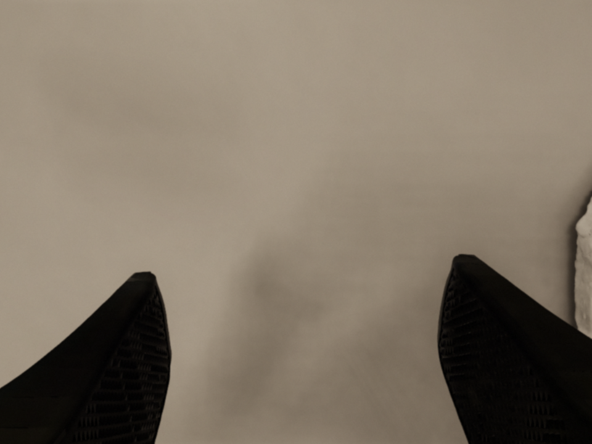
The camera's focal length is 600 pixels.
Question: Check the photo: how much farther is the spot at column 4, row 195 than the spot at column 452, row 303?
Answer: 74 mm

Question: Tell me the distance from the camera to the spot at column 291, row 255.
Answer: 185 mm

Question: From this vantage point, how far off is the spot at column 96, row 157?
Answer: 180 mm

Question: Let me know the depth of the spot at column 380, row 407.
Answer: 195 mm

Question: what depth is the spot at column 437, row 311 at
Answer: 187 mm

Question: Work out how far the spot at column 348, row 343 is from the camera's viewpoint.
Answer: 191 mm

